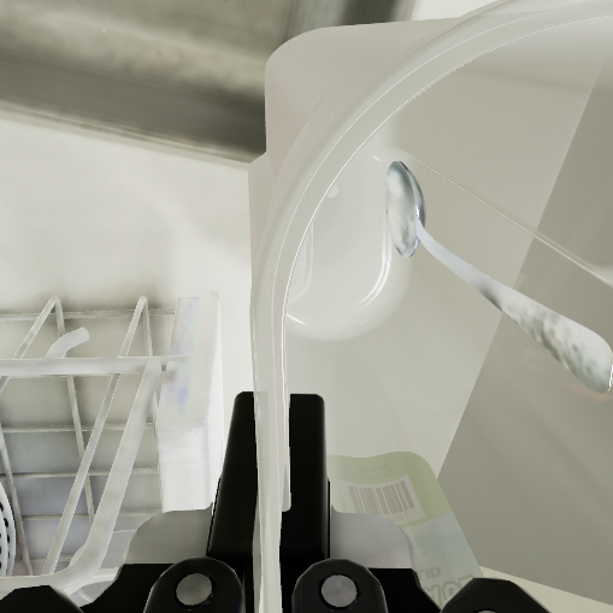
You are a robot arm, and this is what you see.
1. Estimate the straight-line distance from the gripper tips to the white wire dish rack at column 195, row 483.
About 4.0in
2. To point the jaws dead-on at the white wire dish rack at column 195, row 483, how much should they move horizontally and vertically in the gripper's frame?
Left 1.3in, down 2.9in
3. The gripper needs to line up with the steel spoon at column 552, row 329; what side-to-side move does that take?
Right 2.8in
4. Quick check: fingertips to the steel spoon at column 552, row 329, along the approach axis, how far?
About 1.7in
